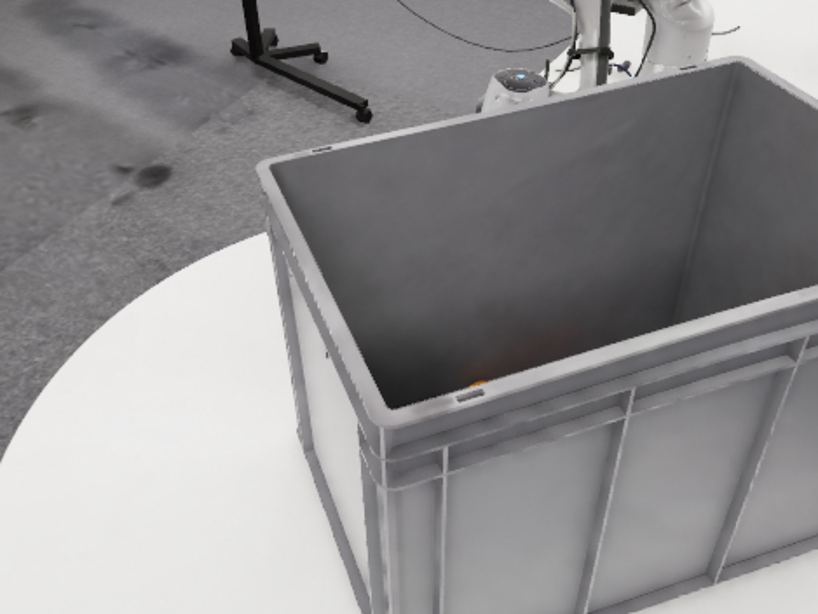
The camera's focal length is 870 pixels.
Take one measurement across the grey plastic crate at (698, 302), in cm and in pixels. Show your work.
Actual span: about 57.6 cm
Edge pixels: (551, 96), (664, 603)
Span in pixels = sqrt((664 - 551)^2 + (603 - 96)^2) = 519 px
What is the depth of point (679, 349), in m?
0.704
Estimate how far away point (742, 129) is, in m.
1.040
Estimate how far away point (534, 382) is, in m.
0.649
